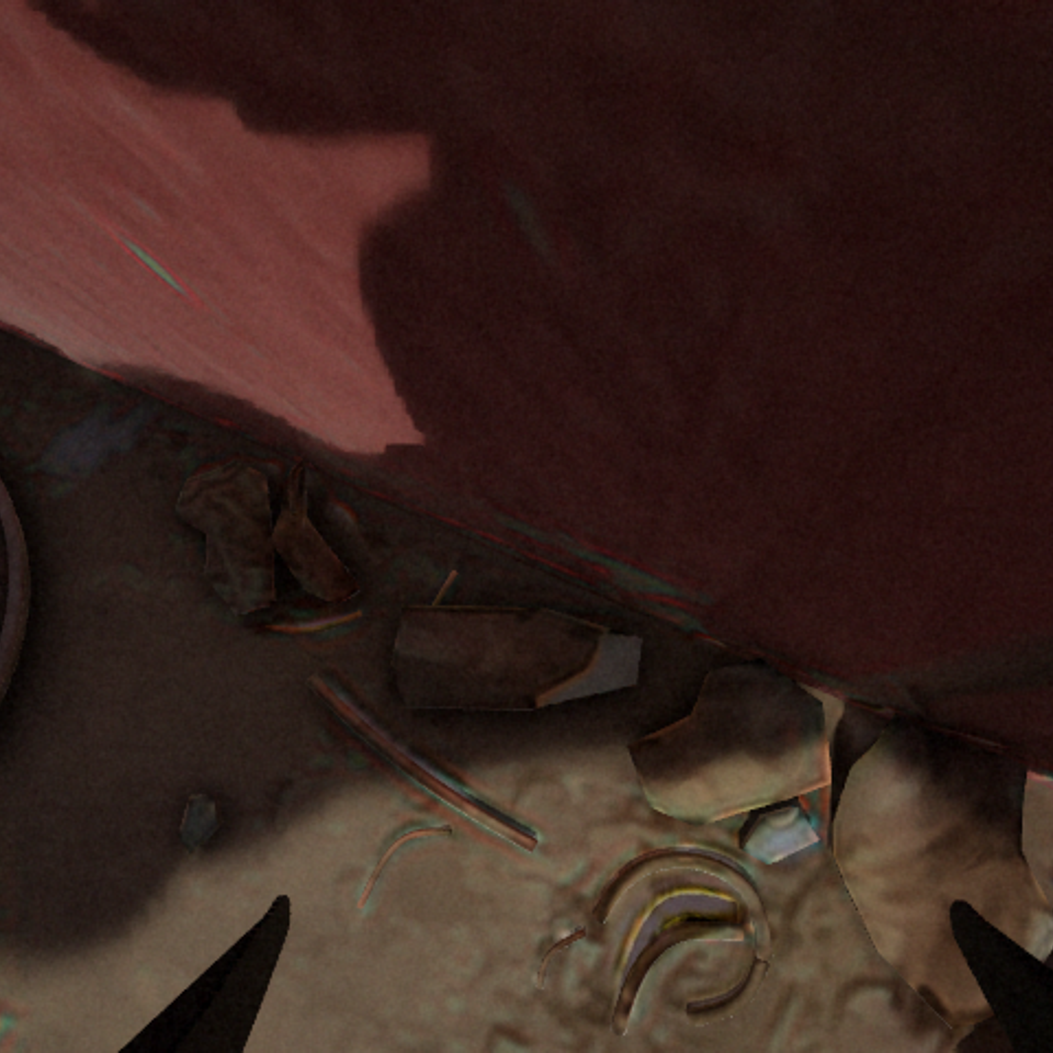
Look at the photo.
**Measure the flat angular scrap for me, longest side.**
7.3 centimeters

**The flat angular scrap — how wide is it in reality?**
3.0 centimeters

**Before I do anything, I need to know how wide the tan leaf at (722,771) is.**
5.3 centimeters

